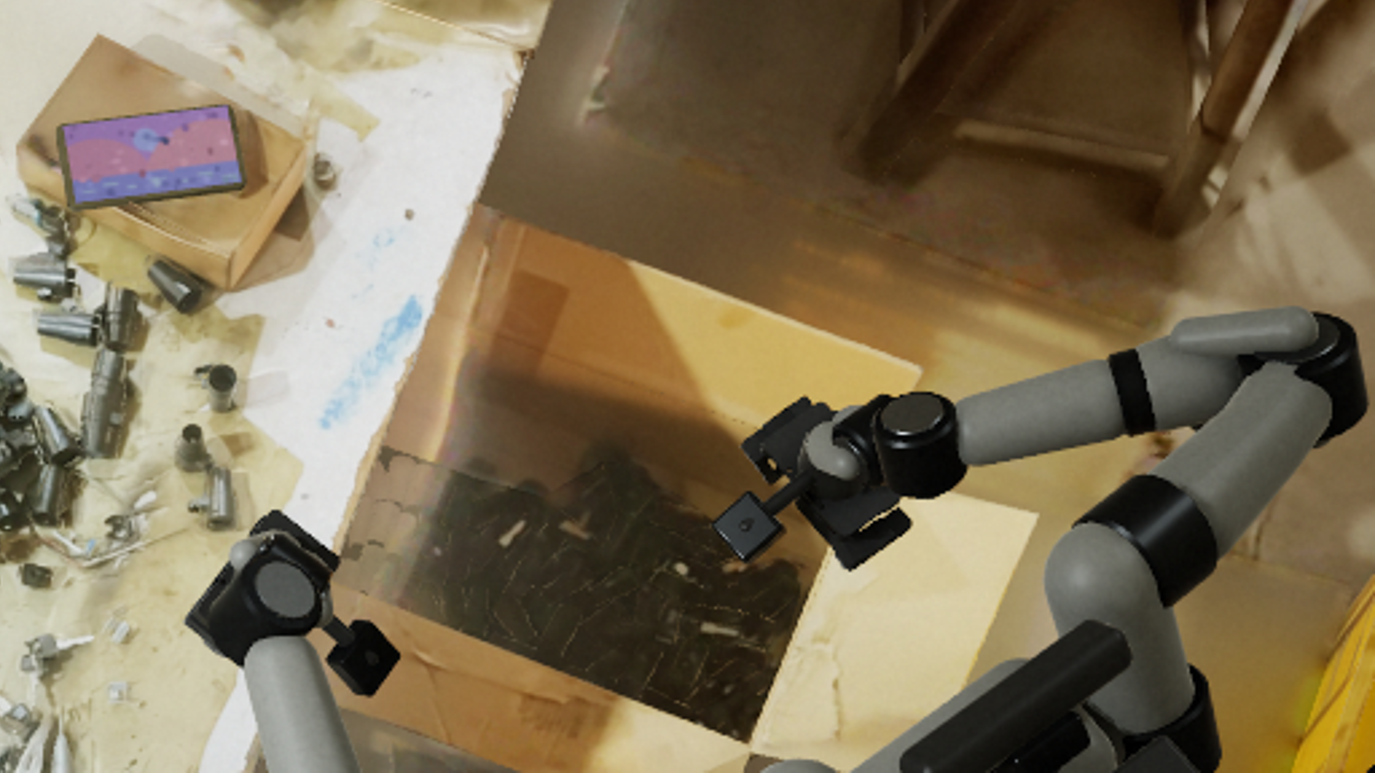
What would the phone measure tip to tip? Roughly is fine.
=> about 14cm
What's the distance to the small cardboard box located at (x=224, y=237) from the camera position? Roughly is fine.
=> about 323cm
